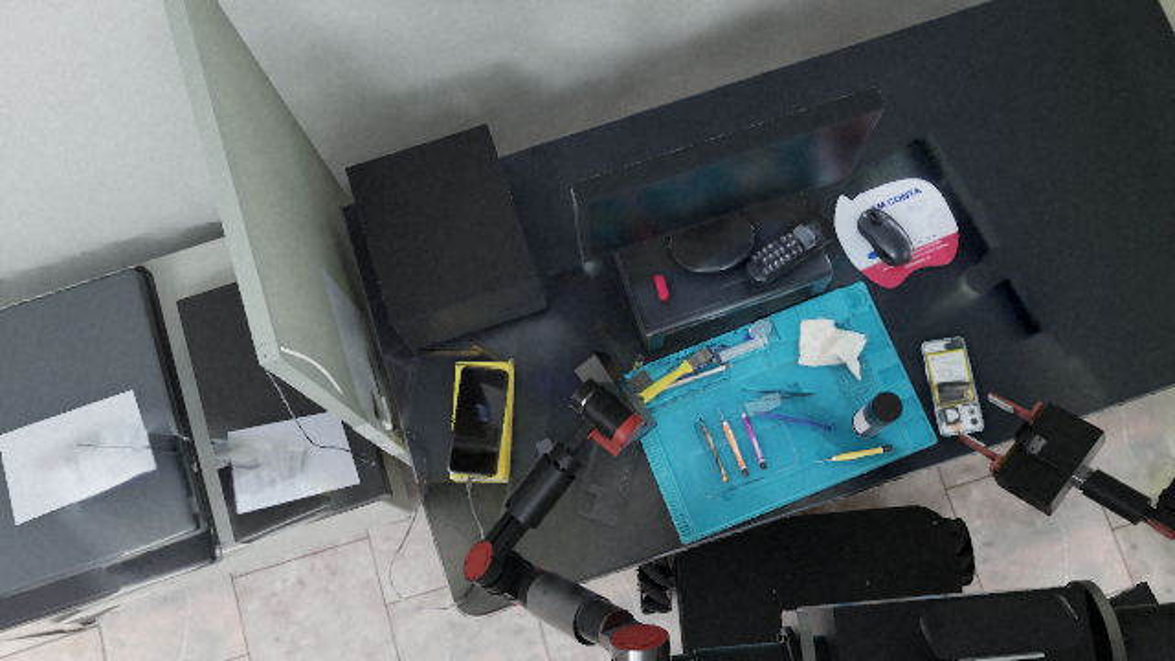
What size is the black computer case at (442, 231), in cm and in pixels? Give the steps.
Actual size ≈ 33.1 cm
Edge pixels: (415, 145), (474, 332)
Size in the image = √((474 − 415)² + (332 − 145)²) = 196 px
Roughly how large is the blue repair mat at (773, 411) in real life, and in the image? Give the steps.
Actual size ≈ 46.4 cm
Edge pixels: (650, 461), (901, 360)
Size in the image = √((901 − 650)² + (461 − 360)²) = 271 px
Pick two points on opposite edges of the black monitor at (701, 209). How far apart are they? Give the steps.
Actual size ≈ 44.6 cm
Edge pixels: (578, 249), (856, 160)
Size in the image = √((856 − 578)² + (249 − 160)²) = 292 px
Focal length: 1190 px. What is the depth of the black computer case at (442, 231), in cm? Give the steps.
Depth = focal length × actual size / size in the image = 1190 × 33.1 / 196 = 201.0 cm
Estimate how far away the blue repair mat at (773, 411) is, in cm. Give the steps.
Depth = focal length × actual size / size in the image = 1190 × 46.4 / 271 = 203.7 cm
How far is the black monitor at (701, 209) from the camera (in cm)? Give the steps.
Depth = focal length × actual size / size in the image = 1190 × 44.6 / 292 = 181.8 cm
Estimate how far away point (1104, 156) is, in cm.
211.7
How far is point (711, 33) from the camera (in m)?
2.361
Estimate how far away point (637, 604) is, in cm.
265.2
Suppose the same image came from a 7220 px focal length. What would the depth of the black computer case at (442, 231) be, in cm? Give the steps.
Depth = focal length × actual size / size in the image = 7220 × 33.1 / 196 = 1219.3 cm
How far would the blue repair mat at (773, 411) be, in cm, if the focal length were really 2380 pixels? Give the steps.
Depth = focal length × actual size / size in the image = 2380 × 46.4 / 271 = 407.5 cm
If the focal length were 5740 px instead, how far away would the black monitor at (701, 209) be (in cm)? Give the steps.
Depth = focal length × actual size / size in the image = 5740 × 44.6 / 292 = 876.7 cm
